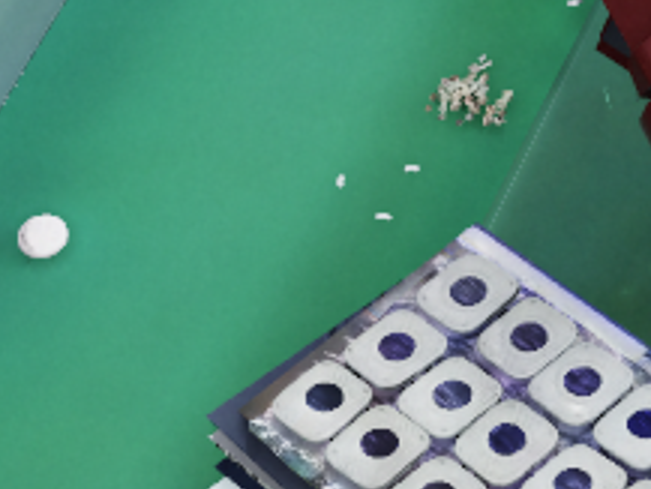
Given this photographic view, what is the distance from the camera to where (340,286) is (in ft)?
8.060

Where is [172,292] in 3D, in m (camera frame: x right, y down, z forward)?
(-0.082, 0.026, 2.465)

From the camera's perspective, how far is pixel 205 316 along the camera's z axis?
8.045 ft

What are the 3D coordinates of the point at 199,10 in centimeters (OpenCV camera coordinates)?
(-7.2, -13.3, 260.3)

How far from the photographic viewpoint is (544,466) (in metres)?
2.167

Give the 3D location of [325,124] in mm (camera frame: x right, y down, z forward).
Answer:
(0, -67, 2536)

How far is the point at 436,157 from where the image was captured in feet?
8.240

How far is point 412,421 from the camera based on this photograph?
2.193m

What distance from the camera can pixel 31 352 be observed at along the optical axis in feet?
8.028

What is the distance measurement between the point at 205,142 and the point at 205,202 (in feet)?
0.147

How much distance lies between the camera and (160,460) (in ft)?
7.841

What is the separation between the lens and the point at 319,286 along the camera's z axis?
2458 mm

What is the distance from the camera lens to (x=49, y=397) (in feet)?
7.957

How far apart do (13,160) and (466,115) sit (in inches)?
9.96
